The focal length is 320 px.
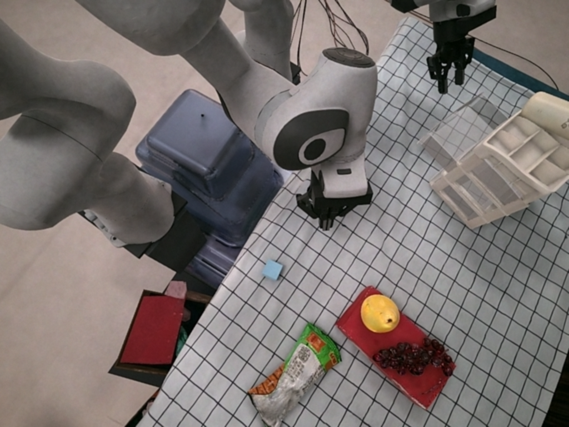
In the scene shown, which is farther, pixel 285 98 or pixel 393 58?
pixel 393 58

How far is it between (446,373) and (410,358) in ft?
0.225

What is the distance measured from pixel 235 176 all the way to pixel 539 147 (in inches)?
29.28

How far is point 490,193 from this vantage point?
0.710 metres

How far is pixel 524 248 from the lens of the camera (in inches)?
32.46

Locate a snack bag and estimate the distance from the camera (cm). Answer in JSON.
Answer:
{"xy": [309, 349], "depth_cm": 67.1}

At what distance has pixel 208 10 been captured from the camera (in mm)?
243

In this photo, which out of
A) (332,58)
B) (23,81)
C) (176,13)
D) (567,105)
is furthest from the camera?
(567,105)

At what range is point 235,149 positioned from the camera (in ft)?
2.779

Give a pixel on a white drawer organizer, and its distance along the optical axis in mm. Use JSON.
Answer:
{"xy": [503, 159], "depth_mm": 636}

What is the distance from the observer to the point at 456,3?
68.5cm

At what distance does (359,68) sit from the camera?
0.387m

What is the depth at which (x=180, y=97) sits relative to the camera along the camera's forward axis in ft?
2.800

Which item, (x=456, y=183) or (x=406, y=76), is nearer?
(x=456, y=183)

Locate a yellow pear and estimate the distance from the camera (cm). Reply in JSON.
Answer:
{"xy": [372, 313], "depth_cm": 64.0}

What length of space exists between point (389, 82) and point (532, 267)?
62.3 centimetres

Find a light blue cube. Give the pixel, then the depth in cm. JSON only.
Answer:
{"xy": [273, 267], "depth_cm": 72.5}

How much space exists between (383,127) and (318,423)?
74.1cm

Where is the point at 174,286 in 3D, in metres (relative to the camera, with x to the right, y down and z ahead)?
(-0.390, 0.258, 1.147)

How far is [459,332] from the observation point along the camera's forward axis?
74.6 centimetres

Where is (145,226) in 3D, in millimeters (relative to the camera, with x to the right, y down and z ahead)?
(-294, 28, 687)
